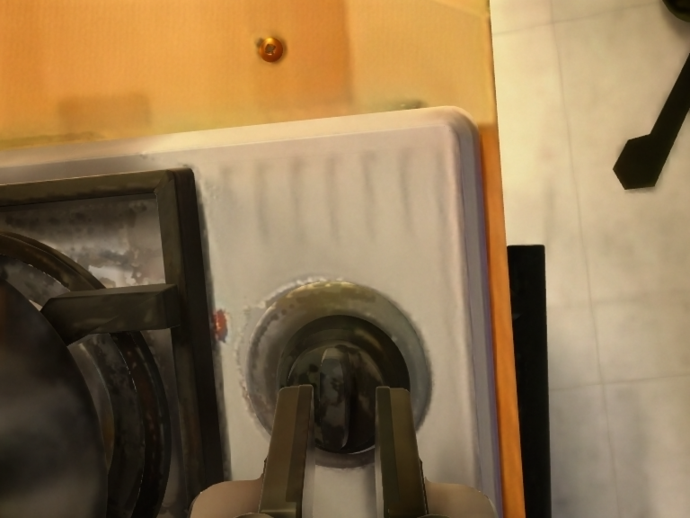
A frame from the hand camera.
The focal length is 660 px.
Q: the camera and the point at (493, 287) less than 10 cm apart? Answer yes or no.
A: No
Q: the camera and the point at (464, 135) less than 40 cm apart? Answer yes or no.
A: Yes
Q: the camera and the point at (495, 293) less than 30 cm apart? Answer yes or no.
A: Yes
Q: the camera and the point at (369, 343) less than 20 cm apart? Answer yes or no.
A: Yes
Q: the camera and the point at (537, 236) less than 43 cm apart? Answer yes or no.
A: No
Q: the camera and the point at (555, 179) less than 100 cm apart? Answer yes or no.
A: Yes
